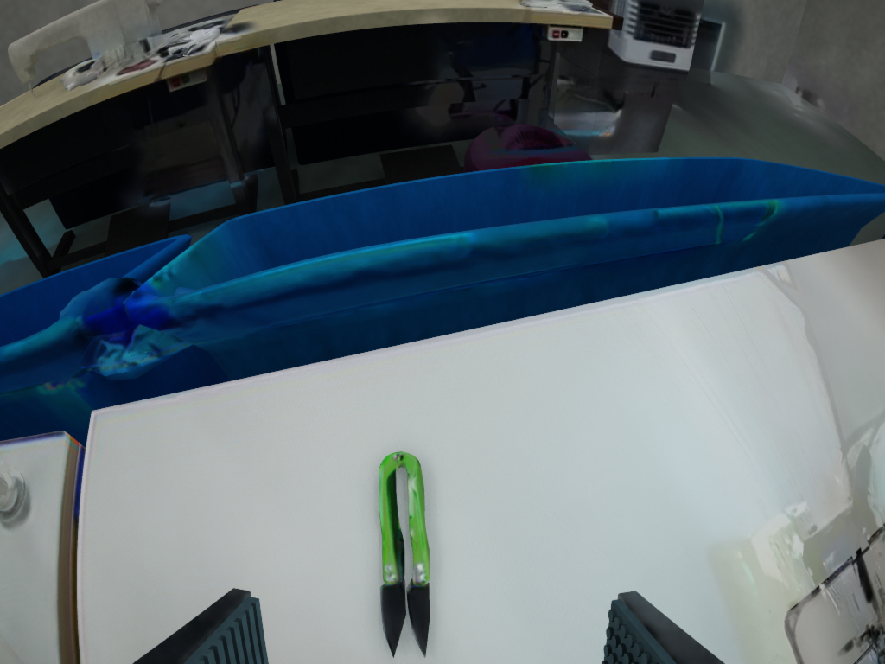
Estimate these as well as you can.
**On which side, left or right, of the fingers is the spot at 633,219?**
right

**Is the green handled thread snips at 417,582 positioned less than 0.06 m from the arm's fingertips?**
no

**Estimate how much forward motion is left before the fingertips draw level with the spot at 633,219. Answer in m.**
about 0.221 m

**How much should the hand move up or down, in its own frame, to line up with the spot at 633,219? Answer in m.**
up 0.194 m

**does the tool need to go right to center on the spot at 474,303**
yes

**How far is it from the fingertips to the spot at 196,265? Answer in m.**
about 0.440 m

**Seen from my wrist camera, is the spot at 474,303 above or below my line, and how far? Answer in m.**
up 0.137 m

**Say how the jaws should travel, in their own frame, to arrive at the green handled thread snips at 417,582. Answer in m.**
left 0.009 m; down 0.030 m; forward 0.092 m

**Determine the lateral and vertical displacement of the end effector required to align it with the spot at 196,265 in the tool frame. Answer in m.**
left 0.256 m; up 0.181 m

